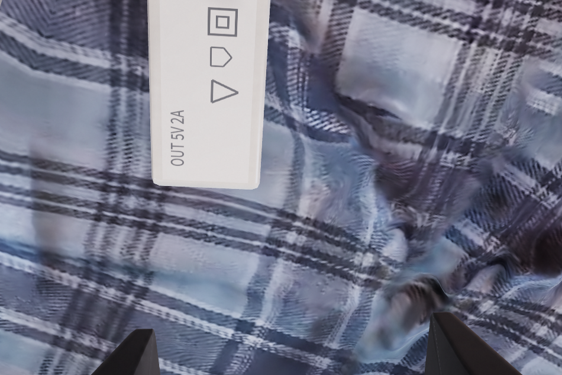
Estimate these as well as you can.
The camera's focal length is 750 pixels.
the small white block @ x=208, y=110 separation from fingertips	5.5 cm.
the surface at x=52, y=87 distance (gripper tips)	11.3 cm.
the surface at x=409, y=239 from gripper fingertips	11.3 cm.
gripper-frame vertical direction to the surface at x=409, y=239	Down.
